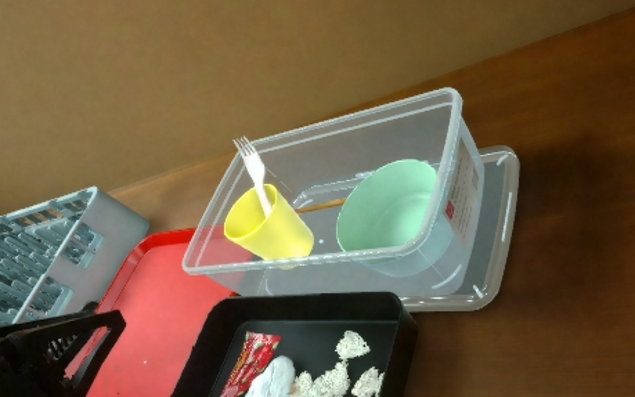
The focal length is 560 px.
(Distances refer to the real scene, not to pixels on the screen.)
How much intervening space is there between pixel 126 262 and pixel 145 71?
298 millimetres

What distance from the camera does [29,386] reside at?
37.2cm

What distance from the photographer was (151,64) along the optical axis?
87.6cm

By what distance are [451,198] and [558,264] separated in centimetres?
10.9

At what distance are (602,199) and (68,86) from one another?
83.7 centimetres

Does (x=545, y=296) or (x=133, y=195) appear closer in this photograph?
(x=545, y=296)

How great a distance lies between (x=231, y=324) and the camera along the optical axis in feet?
2.21

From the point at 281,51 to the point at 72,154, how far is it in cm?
54.9

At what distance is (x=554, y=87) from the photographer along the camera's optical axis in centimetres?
59.8

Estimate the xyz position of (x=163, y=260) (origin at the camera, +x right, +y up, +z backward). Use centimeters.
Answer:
(-22.9, -9.5, -88.5)

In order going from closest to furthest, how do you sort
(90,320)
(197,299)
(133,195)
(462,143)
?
(90,320), (462,143), (197,299), (133,195)

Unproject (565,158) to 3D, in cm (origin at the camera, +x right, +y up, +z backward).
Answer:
(24.4, 4.0, -53.0)

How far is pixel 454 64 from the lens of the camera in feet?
2.38

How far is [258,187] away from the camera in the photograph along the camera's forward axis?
66.1cm

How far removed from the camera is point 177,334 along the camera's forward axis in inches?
29.34

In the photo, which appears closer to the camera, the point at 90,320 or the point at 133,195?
the point at 90,320

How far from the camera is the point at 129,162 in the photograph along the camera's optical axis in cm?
110.7
